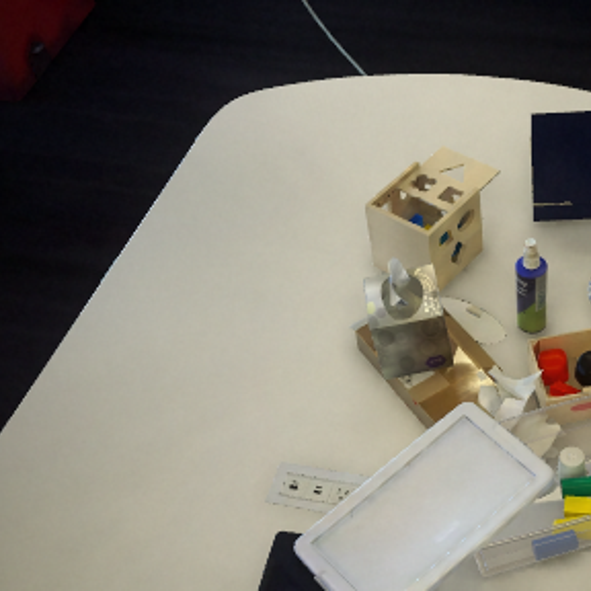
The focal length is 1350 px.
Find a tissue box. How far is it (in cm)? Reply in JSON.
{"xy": [421, 325], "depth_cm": 203.7}
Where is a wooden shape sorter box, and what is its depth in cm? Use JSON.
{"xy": [388, 232], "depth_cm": 227.7}
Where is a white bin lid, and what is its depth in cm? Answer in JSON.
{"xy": [470, 466], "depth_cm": 189.0}
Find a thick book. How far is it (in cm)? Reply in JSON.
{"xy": [583, 150], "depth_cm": 232.2}
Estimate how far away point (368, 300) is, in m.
2.066
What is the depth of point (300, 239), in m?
2.435
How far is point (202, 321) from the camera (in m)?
2.308
